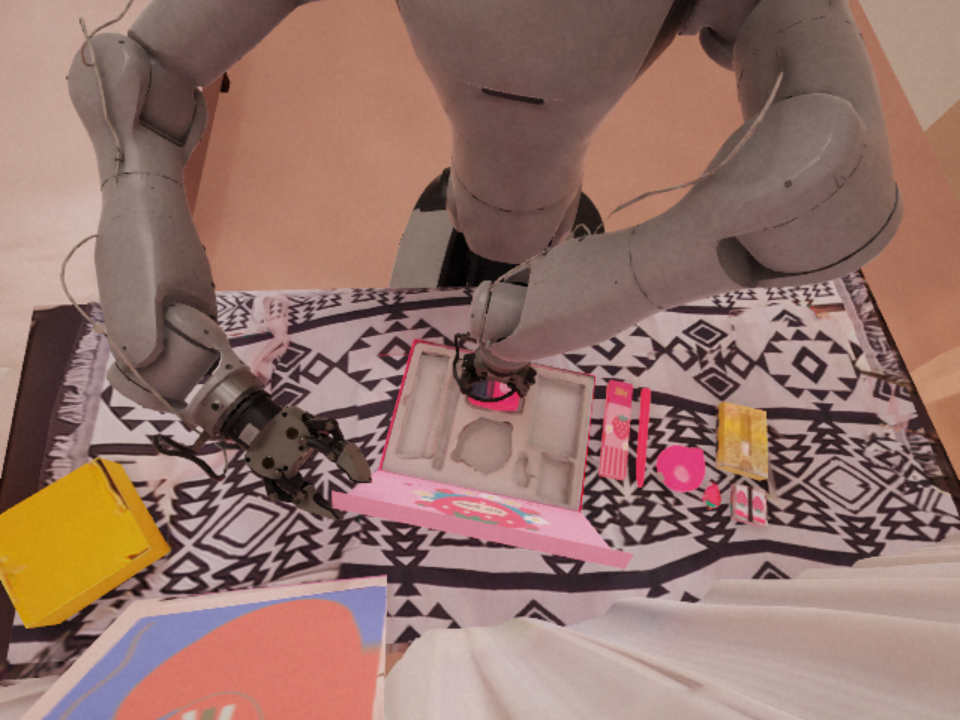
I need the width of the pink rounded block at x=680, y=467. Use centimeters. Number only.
7.9
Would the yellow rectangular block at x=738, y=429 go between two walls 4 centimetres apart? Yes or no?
no
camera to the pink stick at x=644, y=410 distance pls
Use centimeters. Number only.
89.2
